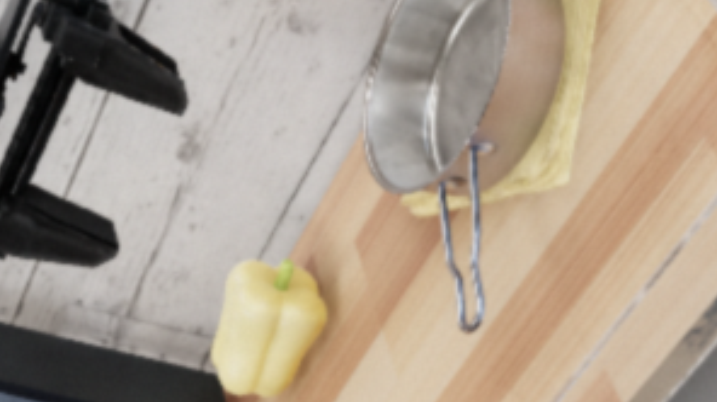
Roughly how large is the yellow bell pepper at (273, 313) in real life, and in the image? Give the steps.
Actual span ≈ 6.5 cm
Endpoints: (256, 392), (285, 259)
Span in the image = √((285 - 256)² + (392 - 259)²) = 136 px
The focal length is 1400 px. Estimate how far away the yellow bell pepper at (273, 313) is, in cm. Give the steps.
Depth = focal length × actual span / span in the image = 1400 × 6.5 / 136 = 66.9 cm
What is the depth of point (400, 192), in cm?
52.3
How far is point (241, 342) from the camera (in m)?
0.637
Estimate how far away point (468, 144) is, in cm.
48.9
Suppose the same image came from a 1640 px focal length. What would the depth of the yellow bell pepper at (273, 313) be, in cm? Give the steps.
Depth = focal length × actual span / span in the image = 1640 × 6.5 / 136 = 78.4 cm
